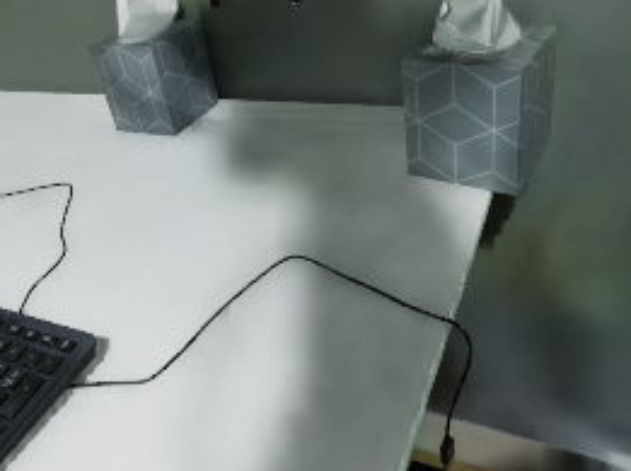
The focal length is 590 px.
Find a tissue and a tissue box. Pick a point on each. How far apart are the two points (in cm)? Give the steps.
Tissue: pixel (470, 27), depth ~ 51.7 cm
Tissue box: pixel (450, 126), depth ~ 57.0 cm
Difference across the image ~ 8.2 cm
Depth difference = 57.0 - 51.7 = 5.3 cm
Distance = sqrt(difference across the image**2 + depth difference**2) = sqrt(8.2**2 + 5.3**2) = 9.8 cm
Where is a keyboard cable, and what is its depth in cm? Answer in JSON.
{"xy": [448, 462], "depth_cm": 52.0}
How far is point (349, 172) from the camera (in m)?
0.656
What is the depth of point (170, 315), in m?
0.501
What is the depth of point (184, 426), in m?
0.401
